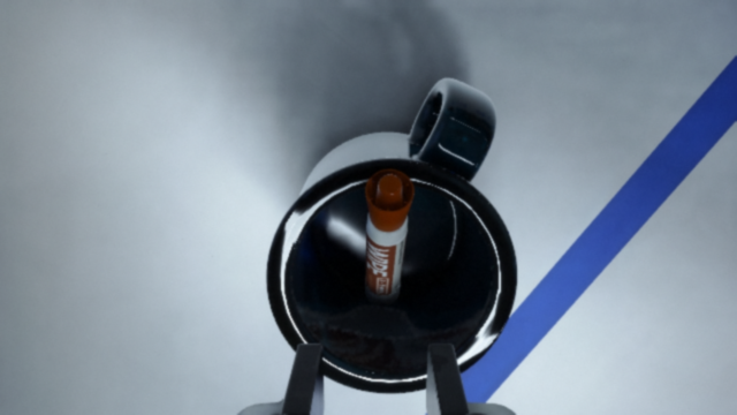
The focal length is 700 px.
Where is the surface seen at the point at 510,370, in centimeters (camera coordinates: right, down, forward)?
(8.2, 9.4, 40.5)

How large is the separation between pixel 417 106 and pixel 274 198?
9.0 cm

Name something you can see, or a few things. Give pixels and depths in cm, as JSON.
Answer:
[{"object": "white marker", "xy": [387, 255], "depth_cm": 30.3}]

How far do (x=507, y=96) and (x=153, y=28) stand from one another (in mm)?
182

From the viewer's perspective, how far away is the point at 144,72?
1.176 ft

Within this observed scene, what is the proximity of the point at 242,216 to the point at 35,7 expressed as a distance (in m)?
0.146

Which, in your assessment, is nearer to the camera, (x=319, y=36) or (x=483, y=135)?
(x=483, y=135)

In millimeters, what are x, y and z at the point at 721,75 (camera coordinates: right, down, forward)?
(180, -67, 359)

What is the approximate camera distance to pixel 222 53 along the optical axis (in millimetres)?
356

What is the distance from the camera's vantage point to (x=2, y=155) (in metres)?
0.371

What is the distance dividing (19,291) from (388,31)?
0.249 meters

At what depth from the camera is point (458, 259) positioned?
1.195ft

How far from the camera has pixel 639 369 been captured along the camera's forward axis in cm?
40.5

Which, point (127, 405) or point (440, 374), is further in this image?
point (127, 405)

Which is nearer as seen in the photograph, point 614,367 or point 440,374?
point 440,374

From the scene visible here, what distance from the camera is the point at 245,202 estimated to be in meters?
0.378

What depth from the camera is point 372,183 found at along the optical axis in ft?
0.889

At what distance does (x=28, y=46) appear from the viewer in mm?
355
